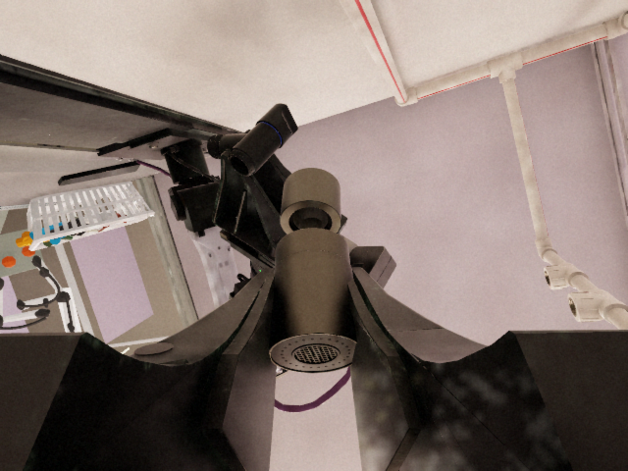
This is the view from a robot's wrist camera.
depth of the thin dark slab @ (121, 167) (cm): 74.1
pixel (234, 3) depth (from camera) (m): 0.298
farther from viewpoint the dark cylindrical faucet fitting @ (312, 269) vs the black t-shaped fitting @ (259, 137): black t-shaped fitting
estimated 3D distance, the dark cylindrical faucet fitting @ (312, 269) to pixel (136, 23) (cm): 25.9
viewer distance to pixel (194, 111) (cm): 55.2
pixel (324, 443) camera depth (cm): 106.1
